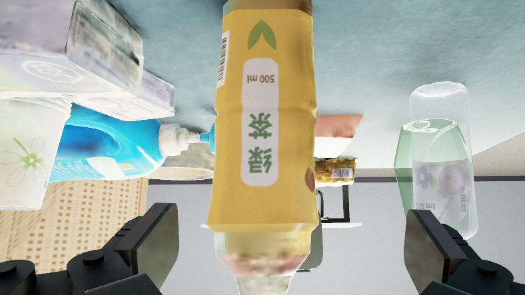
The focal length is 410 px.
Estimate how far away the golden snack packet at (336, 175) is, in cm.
80.5
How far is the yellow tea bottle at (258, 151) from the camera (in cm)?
22.8
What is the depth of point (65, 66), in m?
0.23
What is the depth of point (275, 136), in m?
0.22
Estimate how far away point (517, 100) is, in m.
0.45
